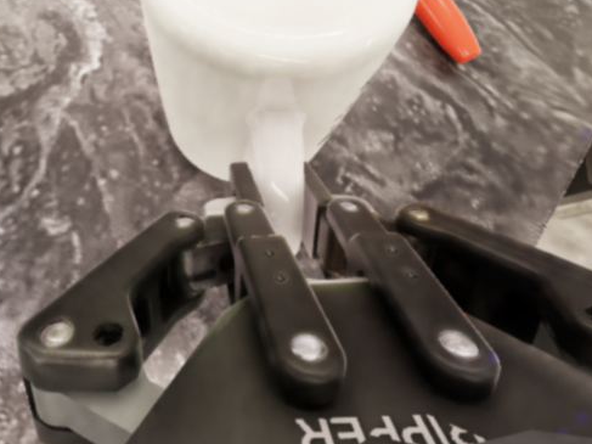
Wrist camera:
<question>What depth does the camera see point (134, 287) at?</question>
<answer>It's roughly 0.092m from the lens.</answer>
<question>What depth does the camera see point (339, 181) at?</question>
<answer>It's roughly 0.251m from the lens.</answer>
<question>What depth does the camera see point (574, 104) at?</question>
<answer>It's roughly 0.295m from the lens.</answer>
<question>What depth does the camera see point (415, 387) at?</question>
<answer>It's roughly 0.082m from the lens.</answer>
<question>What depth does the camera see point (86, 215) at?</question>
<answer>It's roughly 0.211m from the lens.</answer>
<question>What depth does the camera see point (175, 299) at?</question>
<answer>It's roughly 0.121m from the lens.</answer>
